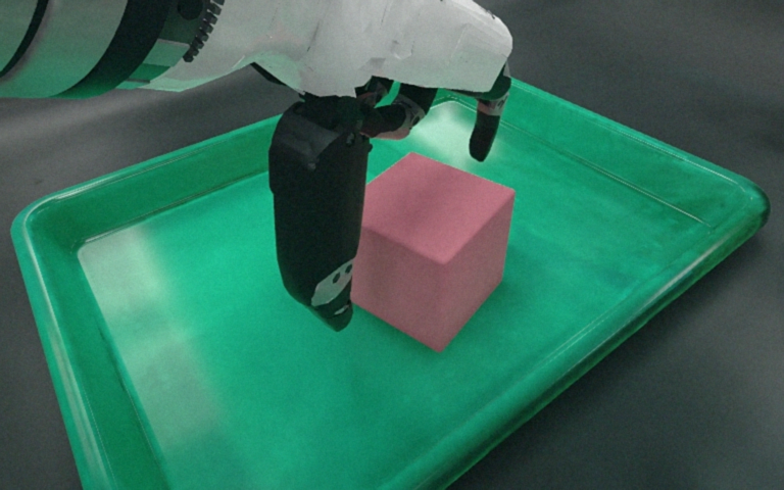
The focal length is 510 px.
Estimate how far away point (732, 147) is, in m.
0.362
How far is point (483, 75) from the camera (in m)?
0.164
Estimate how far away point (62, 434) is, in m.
0.214
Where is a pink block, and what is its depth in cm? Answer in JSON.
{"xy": [431, 288], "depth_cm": 21.0}
